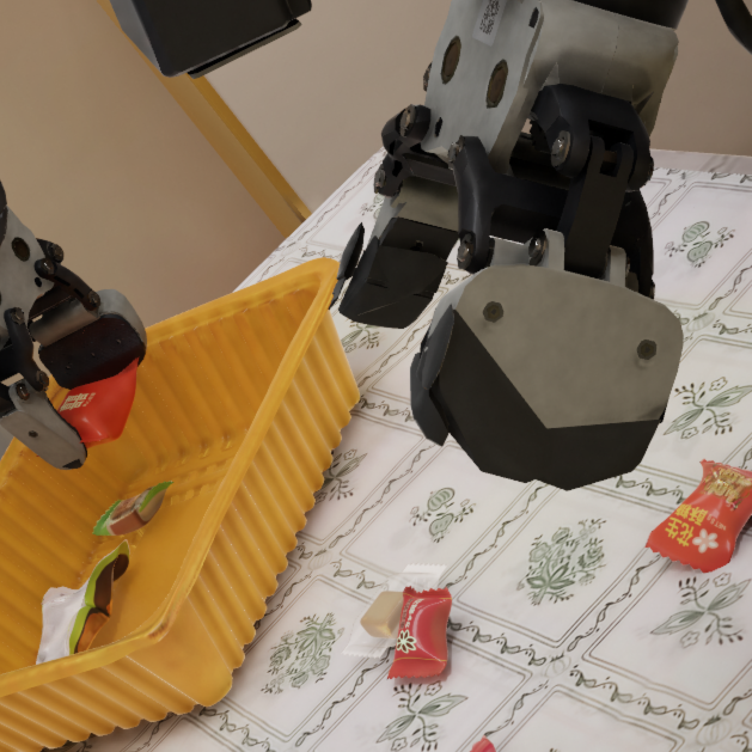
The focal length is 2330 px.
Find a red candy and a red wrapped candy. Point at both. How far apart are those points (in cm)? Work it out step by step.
Red candy: pixel (420, 637), depth ≈ 93.4 cm
Red wrapped candy: pixel (697, 521), depth ≈ 86.4 cm
Difference in the image plane ≈ 10.8 cm
Depth difference = 93.4 - 86.4 = 7.0 cm
Straight-line distance = √(difference in the image plane² + depth difference²) = √(10.8² + 7.0²) = 12.9 cm
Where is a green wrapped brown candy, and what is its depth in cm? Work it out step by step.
Pixel: (128, 515)
Opposite edges: (93, 529), (162, 500)
Apparent span = √((162 - 93)² + (529 - 500)²) = 75 px
Physical span ≈ 4.0 cm
Depth = focal length × physical span / apparent span = 2330 × 4.0 / 75 = 124.3 cm
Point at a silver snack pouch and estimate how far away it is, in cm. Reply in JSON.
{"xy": [84, 610], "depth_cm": 112.9}
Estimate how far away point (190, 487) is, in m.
1.212
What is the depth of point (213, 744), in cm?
100.5
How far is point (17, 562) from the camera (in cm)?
119.9
